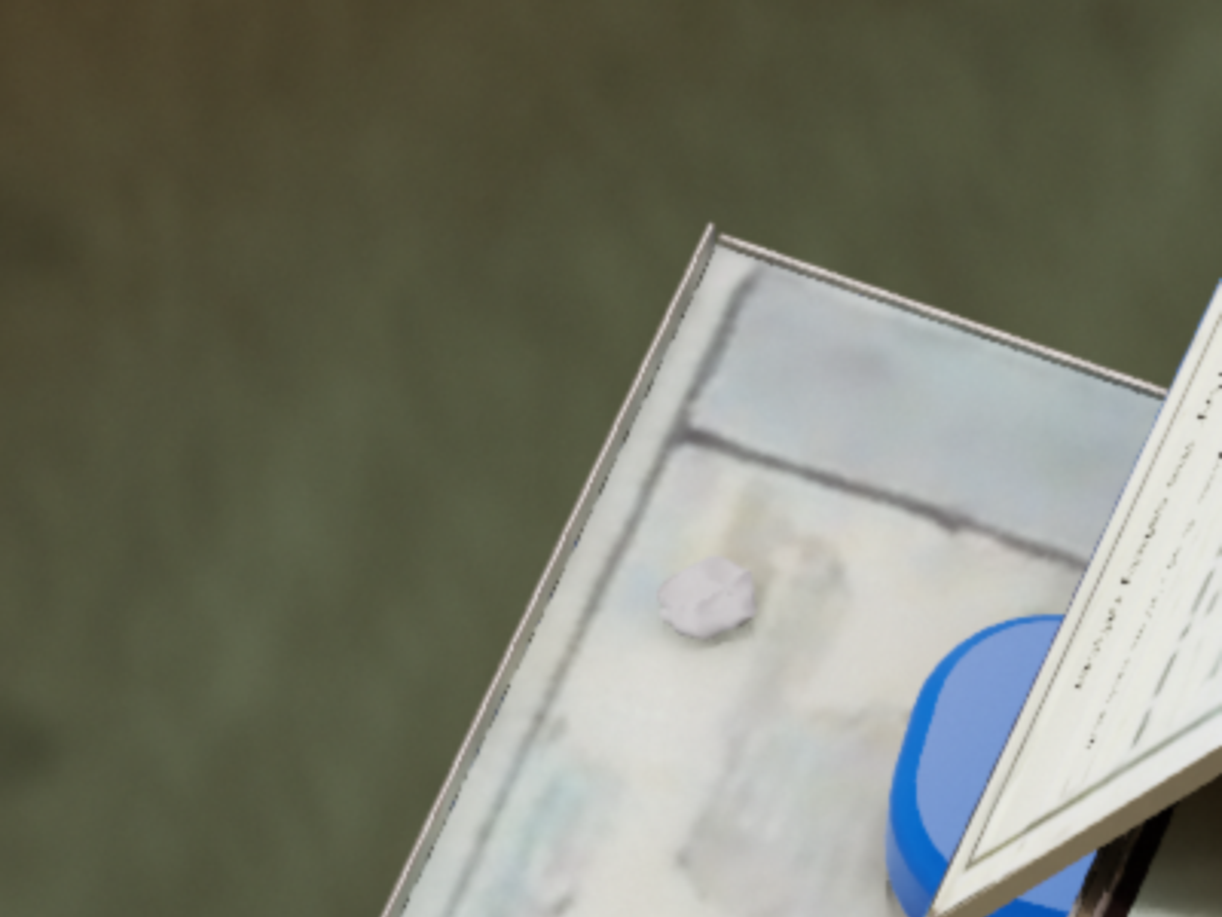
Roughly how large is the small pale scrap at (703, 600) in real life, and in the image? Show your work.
Actual size ≈ 2.0 cm
Edges: (666, 620), (751, 577)
Apparent size = √((751 - 666)² + (620 - 577)²) = 95 px
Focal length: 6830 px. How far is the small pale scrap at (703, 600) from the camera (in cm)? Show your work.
Distance = focal length · actual size / apparent size = 6830 · 2.0 / 95 = 143.8 cm
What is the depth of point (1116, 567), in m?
0.821
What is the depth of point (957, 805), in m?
1.359
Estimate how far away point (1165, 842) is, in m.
0.788
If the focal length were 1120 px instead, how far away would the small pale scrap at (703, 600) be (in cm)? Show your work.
Distance = focal length · actual size / apparent size = 1120 · 2.0 / 95 = 23.6 cm
